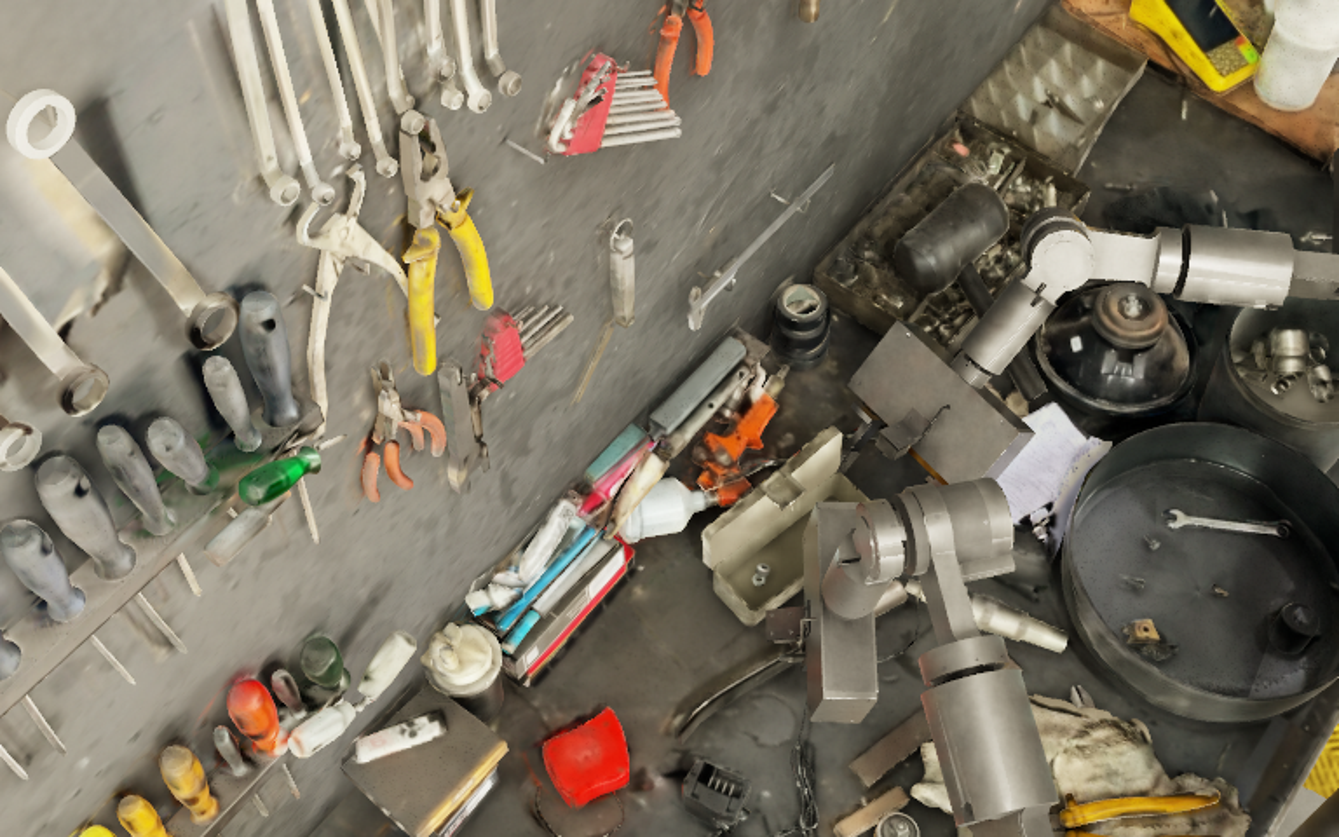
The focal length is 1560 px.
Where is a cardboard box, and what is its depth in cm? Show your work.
Pixel: (436, 778)
Edges: (380, 807), (468, 712)
Span in pixels = √((468 − 380)² + (807 − 712)²) = 129 px
Physical span ≈ 10.9 cm
Distance from the camera = focal length × physical span ÷ span in pixels = 1560 × 10.9 ÷ 129 = 131.8 cm
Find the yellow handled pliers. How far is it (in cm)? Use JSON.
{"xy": [422, 332], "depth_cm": 104.6}
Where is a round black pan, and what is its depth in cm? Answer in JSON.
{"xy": [1231, 473], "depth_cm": 156.7}
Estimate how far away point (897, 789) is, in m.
1.393
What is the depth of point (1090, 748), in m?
1.404
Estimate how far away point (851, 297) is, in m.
1.674
